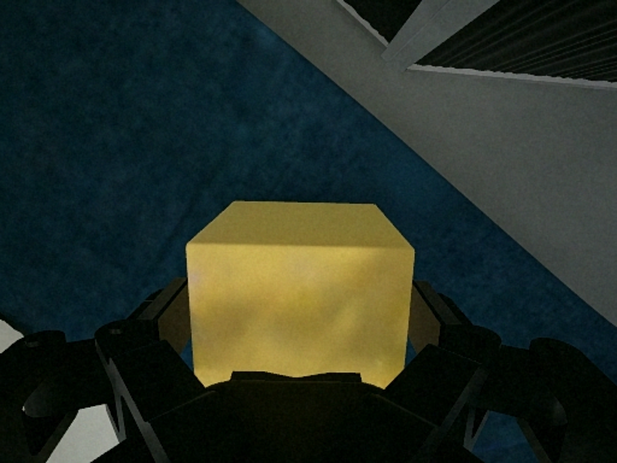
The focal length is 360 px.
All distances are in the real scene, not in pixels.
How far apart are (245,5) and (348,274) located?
2.838ft

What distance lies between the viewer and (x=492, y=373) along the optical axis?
3.77 inches

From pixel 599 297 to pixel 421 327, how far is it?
1137 mm

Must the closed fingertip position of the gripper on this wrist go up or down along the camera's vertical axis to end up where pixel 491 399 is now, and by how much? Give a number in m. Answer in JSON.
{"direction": "down", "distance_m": 0.019}

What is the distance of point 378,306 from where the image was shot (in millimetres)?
113

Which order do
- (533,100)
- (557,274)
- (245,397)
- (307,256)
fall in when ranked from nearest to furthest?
(245,397)
(307,256)
(533,100)
(557,274)

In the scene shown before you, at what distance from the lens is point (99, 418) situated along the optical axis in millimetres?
206

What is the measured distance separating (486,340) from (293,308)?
2.20 inches

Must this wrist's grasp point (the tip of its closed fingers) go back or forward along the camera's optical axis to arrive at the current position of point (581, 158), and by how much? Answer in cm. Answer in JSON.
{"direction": "forward", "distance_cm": 71.9}

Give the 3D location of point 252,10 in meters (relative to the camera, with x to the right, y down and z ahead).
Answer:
(-0.124, -0.490, 0.793)

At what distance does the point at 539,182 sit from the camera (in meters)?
0.888

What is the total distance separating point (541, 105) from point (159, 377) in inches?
39.92

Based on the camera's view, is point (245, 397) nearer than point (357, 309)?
Yes

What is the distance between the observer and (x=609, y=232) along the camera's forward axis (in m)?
0.920

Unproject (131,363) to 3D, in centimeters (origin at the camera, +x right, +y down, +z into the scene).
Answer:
(-3.8, 2.9, 7.8)

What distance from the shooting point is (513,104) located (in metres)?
0.840

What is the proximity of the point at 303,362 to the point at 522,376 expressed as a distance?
0.207 feet

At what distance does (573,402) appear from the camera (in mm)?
77

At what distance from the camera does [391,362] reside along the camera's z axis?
0.118 m

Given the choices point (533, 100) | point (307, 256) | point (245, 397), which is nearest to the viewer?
point (245, 397)

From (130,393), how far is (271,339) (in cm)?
5.3

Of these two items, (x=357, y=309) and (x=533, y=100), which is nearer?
(x=357, y=309)

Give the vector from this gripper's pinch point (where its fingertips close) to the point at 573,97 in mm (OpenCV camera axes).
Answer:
(620, -340, 682)

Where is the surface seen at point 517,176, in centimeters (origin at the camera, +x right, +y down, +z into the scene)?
(51.7, -13.6, 88.5)

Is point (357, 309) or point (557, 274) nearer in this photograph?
point (357, 309)

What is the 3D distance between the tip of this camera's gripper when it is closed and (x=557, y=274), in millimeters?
1045

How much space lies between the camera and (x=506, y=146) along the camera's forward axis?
2.840 ft
